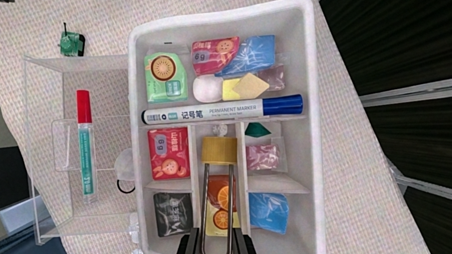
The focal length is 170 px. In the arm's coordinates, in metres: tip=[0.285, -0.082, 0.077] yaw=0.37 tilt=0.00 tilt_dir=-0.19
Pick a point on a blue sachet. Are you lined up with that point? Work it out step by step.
Blue sachet: pixel (248, 56)
Spot straight below the gripper: (215, 230)
Gap right in the picture ≈ 0.032 m
Gap up in the picture ≈ 0.160 m
Picture right, in the arm's axes = (cos(yaw), sin(yaw)) = (cos(0.37), sin(0.37)) = (0.932, 0.362)
Picture up, in the arm's axes = (-sin(yaw), cos(yaw)) = (-0.362, 0.932)
Move = gap right × picture right + gap up × picture up = 0.032 × (0.932, 0.362) + 0.160 × (-0.362, 0.932) = (-0.028, 0.161) m
New position = tip + move = (0.285, -0.082) + (-0.028, 0.161) = (0.257, 0.079) m
Distance to move = √((-0.028)² + 0.161²) = 0.163 m
Lined up (within 0.02 m)? 0.163 ≥ 0.02, so no
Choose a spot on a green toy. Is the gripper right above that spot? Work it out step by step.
Green toy: pixel (68, 39)
Spot straight below the gripper: (215, 230)
Gap right in the picture ≈ -0.283 m
Gap up in the picture ≈ 0.265 m
Picture right, in the arm's axes = (cos(yaw), sin(yaw)) = (cos(0.37), sin(0.37)) = (0.932, 0.362)
Picture up, in the arm's axes = (-sin(yaw), cos(yaw)) = (-0.362, 0.932)
Move = gap right × picture right + gap up × picture up = -0.283 × (0.932, 0.362) + 0.265 × (-0.362, 0.932) = (-0.360, 0.145) m
New position = tip + move = (0.285, -0.082) + (-0.360, 0.145) = (-0.075, 0.063) m
Distance to move = √((-0.360)² + 0.145²) = 0.388 m
Lined up (within 0.02 m)? 0.388 ≥ 0.02, so no
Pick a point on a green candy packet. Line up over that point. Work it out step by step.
Green candy packet: pixel (161, 58)
Spot straight below the gripper: (215, 230)
Gap right in the picture ≈ -0.049 m
Gap up in the picture ≈ 0.158 m
Picture right, in the arm's axes = (cos(yaw), sin(yaw)) = (cos(0.37), sin(0.37)) = (0.932, 0.362)
Picture up, in the arm's axes = (-sin(yaw), cos(yaw)) = (-0.362, 0.932)
Move = gap right × picture right + gap up × picture up = -0.049 × (0.932, 0.362) + 0.158 × (-0.362, 0.932) = (-0.103, 0.130) m
New position = tip + move = (0.285, -0.082) + (-0.103, 0.130) = (0.182, 0.048) m
Distance to move = √((-0.103)² + 0.130²) = 0.166 m
Lined up to begin with (within 0.02 m)? 0.166 ≥ 0.02, so no
